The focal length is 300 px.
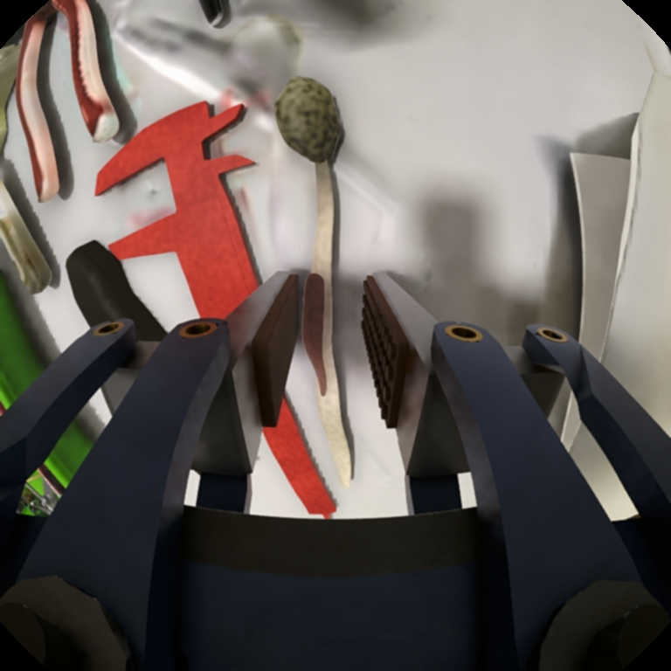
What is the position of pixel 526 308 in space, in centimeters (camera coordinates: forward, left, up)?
(11.7, -8.5, 1.2)

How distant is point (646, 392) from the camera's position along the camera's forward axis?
6.4cm

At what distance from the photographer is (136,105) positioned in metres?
0.080

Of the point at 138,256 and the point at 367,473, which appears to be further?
the point at 367,473

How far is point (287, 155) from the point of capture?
0.093 m

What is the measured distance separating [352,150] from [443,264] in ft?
0.178

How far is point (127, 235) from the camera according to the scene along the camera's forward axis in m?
0.098

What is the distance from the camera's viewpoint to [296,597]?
0.015 meters

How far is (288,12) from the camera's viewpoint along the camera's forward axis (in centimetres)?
6.7

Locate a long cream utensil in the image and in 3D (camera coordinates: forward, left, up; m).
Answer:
(314, 135), at (0.081, 0.007, 0.063)

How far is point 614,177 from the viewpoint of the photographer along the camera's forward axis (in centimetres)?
7.8

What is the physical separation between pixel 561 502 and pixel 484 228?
11.1cm

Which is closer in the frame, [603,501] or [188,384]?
[188,384]

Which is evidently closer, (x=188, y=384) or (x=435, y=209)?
(x=188, y=384)

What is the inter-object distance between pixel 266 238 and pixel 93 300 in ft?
0.269

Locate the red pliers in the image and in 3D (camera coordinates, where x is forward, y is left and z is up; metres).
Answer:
(99, 107), at (0.066, 0.089, 0.086)

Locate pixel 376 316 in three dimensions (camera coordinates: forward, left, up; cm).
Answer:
(7.3, -1.0, 0.5)

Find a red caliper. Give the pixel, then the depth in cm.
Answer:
(209, 247), 10.2 cm

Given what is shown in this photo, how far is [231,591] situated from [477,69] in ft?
0.488

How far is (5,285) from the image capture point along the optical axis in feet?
0.341
